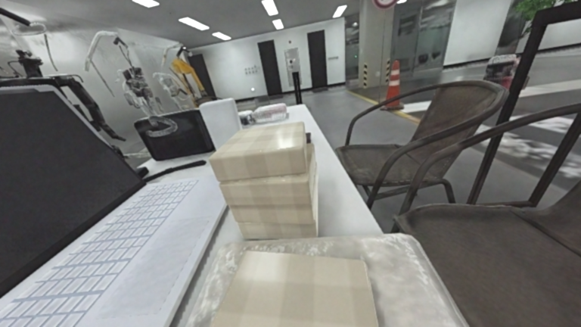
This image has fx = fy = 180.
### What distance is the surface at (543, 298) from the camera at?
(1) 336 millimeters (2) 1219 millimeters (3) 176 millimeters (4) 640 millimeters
1

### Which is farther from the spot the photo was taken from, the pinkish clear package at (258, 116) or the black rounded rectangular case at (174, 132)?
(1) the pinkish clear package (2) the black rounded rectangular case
1

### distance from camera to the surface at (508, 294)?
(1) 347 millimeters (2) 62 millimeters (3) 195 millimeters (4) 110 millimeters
1

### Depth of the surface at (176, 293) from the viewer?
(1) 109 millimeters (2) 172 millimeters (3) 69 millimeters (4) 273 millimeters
2

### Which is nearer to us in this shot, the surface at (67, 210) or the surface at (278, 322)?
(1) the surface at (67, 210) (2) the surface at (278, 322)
2

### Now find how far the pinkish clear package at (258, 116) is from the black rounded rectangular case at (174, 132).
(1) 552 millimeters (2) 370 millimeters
2

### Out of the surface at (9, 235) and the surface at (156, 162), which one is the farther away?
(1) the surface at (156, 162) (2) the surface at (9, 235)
1

